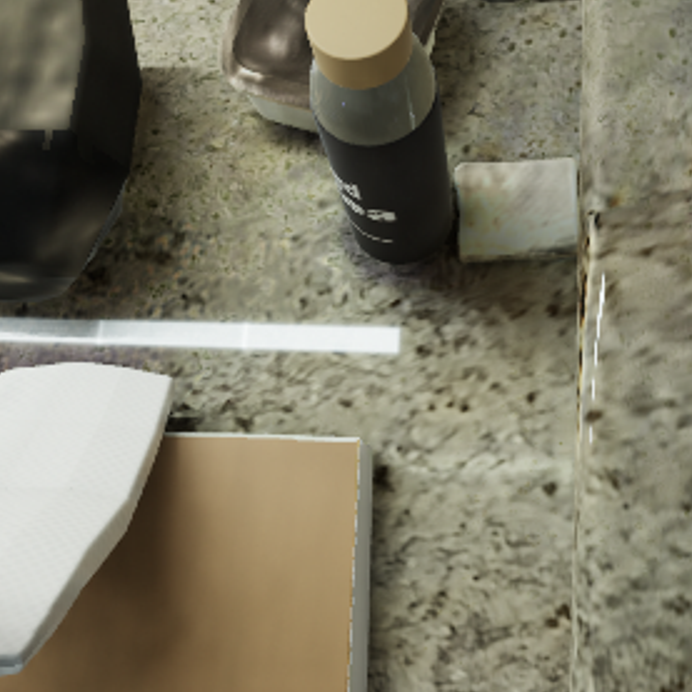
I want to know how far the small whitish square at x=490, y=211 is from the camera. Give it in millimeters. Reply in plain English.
Seen from the camera, the small whitish square at x=490, y=211 lies at a depth of 715 mm.
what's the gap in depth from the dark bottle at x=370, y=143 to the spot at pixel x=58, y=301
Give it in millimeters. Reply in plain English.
Relative to the dark bottle at x=370, y=143, the spot at pixel x=58, y=301 is further back by 184 mm.
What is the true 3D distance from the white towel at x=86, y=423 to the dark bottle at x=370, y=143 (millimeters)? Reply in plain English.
The direct distance between the white towel at x=86, y=423 and the dark bottle at x=370, y=143 works out to 232 mm.
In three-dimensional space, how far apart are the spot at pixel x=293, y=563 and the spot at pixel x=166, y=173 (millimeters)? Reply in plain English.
The segment joining the spot at pixel x=293, y=563 and the spot at pixel x=166, y=173 has a length of 307 mm.
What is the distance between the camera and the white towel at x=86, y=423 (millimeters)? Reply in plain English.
In camera coordinates, the white towel at x=86, y=423 has a depth of 627 mm.
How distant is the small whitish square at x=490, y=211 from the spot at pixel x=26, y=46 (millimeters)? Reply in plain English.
distance from the spot at pixel x=26, y=46 to the small whitish square at x=490, y=211 is roughly 310 mm
